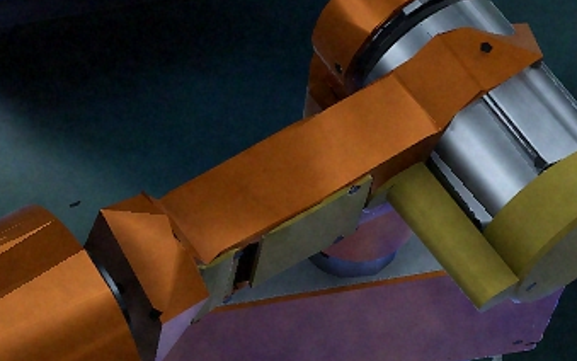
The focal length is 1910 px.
Give me the range from the camera to point (247, 7). Measure in metres.
Somewhere near 1.130 metres.

Depth estimate for point (70, 189), please. Measure in metres.
Somewhere near 1.033 metres.

Depth estimate for point (135, 234), please. Measure in metres.
I'd estimate 0.472 metres.

Could you figure out which of point (135, 263) and point (189, 130) is farther away?
Point (189, 130) is further away.

What's the range from the camera to point (496, 147)? Measure in metres.
0.501 metres, roughly.

